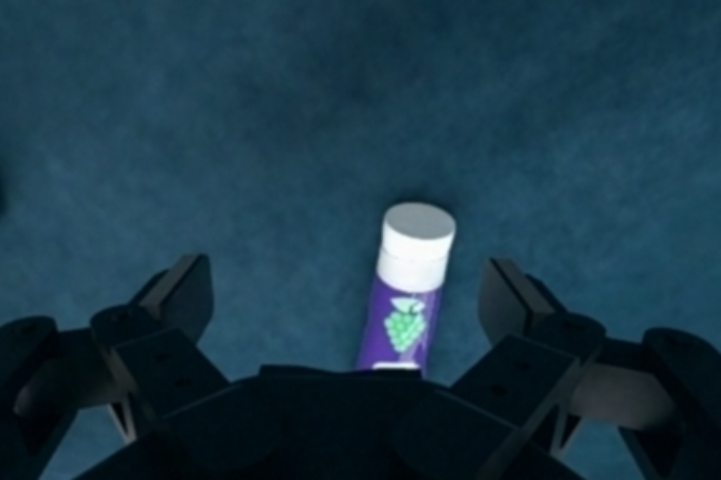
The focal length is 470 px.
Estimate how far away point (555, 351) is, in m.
0.083
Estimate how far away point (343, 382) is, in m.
0.085
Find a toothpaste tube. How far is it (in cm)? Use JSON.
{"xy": [395, 306], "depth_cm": 23.2}
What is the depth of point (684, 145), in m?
0.215
